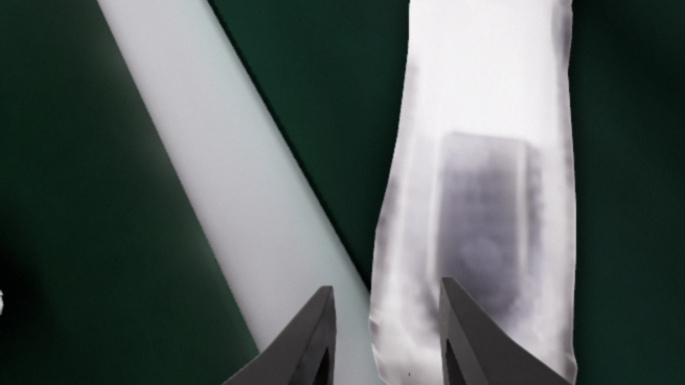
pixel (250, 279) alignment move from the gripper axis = left 4.9cm, down 2.9cm
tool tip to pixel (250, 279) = 7.1cm
